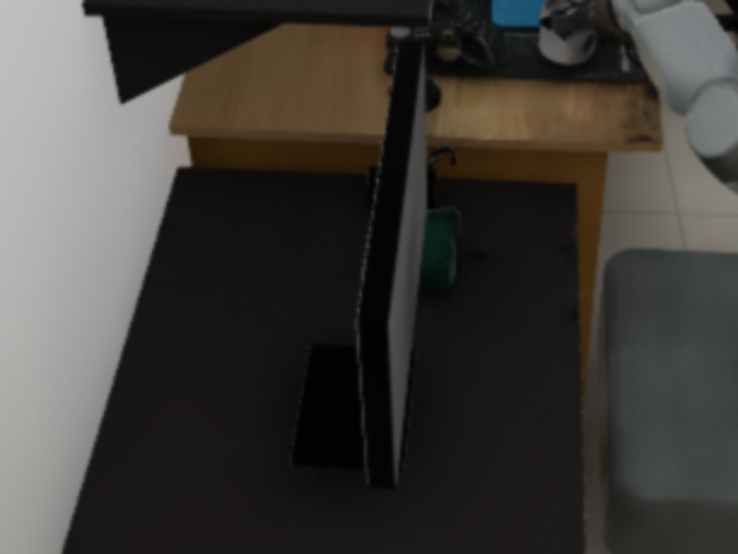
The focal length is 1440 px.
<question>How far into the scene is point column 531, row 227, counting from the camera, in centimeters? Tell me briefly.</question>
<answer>It's 206 centimetres away.</answer>
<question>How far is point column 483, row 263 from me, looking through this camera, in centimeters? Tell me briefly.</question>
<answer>I'd estimate 201 centimetres.</answer>
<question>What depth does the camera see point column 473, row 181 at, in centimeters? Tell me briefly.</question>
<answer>Point column 473, row 181 sits about 213 centimetres away.</answer>
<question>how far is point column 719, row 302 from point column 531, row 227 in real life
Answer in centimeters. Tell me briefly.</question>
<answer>About 66 centimetres, straight-line.</answer>
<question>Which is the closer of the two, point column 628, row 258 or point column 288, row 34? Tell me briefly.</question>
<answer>Looks like point column 288, row 34.</answer>
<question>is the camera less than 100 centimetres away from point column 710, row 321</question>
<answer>nope</answer>
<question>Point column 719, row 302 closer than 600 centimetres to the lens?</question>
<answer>yep</answer>
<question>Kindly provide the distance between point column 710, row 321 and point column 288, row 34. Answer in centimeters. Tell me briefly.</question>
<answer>Approximately 91 centimetres.</answer>
